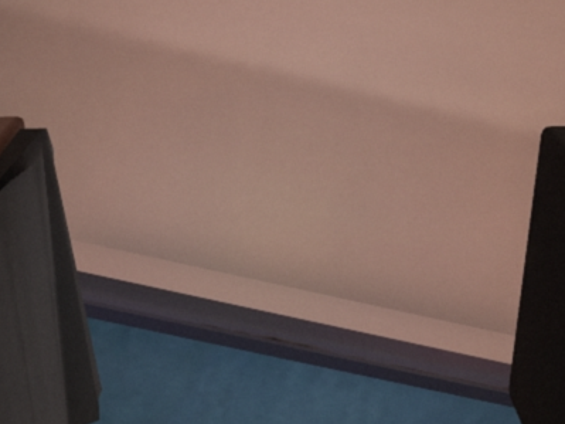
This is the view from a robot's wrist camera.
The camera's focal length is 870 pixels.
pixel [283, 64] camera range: 130 millimeters.
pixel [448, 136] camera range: 132 millimeters.
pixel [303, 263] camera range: 135 millimeters.
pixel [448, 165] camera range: 133 millimeters.
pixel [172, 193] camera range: 132 millimeters.
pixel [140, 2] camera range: 128 millimeters.
